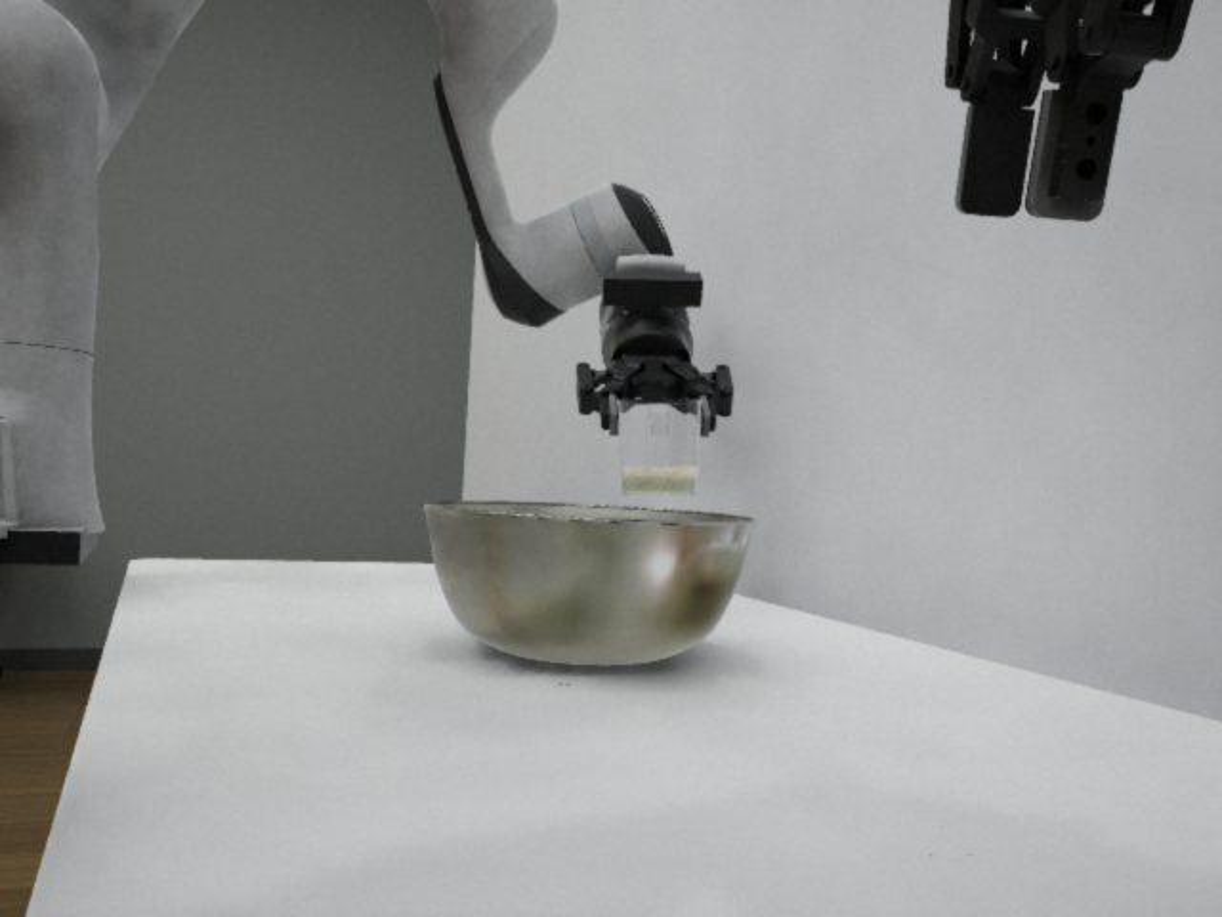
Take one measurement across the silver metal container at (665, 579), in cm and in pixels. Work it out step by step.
Physical size ~ 18.0 cm
Edge pixels: (437, 577), (735, 591)
Size in the image = sqrt((735 - 437)**2 + (591 - 577)**2) = 298 px
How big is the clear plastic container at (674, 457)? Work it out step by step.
Physical size ~ 7.7 cm
Edge pixels: (658, 399), (658, 494)
Size in the image = 494 - 399 = 95 px
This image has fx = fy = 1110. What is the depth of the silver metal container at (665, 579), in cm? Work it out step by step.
Distance from the camera = focal length * physical size / size in the image = 1110 * 18.0 / 298 = 67.0 cm
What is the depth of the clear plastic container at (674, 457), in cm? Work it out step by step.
Distance from the camera = focal length * physical size / size in the image = 1110 * 7.7 / 95 = 90.0 cm
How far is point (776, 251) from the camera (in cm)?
108.7
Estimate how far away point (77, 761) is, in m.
0.414
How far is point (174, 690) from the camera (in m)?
0.542
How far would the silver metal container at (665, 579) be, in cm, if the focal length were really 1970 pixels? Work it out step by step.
Distance from the camera = focal length * physical size / size in the image = 1970 * 18.0 / 298 = 119.0 cm
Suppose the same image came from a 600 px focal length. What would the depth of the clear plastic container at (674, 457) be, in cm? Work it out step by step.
Distance from the camera = focal length * physical size / size in the image = 600 * 7.7 / 95 = 48.6 cm
